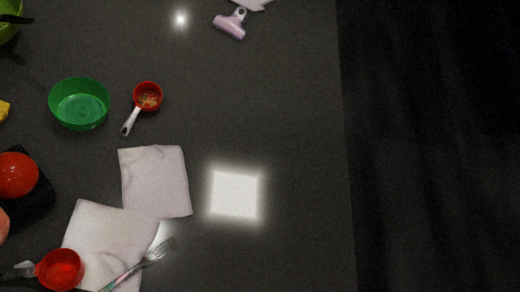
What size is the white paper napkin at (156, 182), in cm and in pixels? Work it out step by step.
Physical span ~ 13.2 cm
Edges: (122, 187), (187, 179)
Apparent span = sqrt((187 - 122)**2 + (187 - 179)**2) = 65 px
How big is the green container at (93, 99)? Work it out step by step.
Physical span ~ 11.9 cm
Edges: (48, 104), (109, 104)
Apparent span = 109 - 48 = 61 px
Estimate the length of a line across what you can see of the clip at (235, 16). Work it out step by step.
Physical span ~ 8.6 cm
Edges: (226, 33), (242, 5)
Apparent span = sqrt((242 - 226)**2 + (33 - 5)**2) = 32 px
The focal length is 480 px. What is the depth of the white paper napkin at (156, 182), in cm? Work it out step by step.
Depth = focal length * physical span / apparent span = 480 * 13.2 / 65 = 97.5 cm
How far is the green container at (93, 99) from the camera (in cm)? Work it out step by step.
Depth = focal length * physical span / apparent span = 480 * 11.9 / 61 = 93.6 cm
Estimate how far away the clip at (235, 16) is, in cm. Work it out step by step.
Depth = focal length * physical span / apparent span = 480 * 8.6 / 32 = 129.0 cm
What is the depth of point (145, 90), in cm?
107.0
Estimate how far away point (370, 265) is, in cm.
204.6
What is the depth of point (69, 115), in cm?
100.2
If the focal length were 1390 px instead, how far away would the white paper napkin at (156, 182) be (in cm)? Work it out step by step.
Depth = focal length * physical span / apparent span = 1390 * 13.2 / 65 = 282.3 cm
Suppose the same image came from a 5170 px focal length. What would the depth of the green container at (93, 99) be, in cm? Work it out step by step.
Depth = focal length * physical span / apparent span = 5170 * 11.9 / 61 = 1008.6 cm
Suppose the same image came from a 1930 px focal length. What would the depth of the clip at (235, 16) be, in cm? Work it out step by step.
Depth = focal length * physical span / apparent span = 1930 * 8.6 / 32 = 518.7 cm
